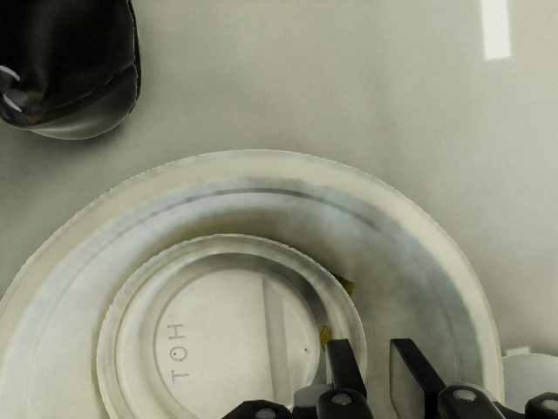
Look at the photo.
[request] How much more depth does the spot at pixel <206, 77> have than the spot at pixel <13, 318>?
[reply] 0.052 m
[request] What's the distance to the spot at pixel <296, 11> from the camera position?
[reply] 0.188 m
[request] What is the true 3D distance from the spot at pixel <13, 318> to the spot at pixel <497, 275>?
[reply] 0.179 m
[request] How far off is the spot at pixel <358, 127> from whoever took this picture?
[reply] 0.196 m
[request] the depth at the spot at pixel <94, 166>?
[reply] 0.184 m
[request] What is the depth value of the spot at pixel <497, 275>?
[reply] 0.211 m
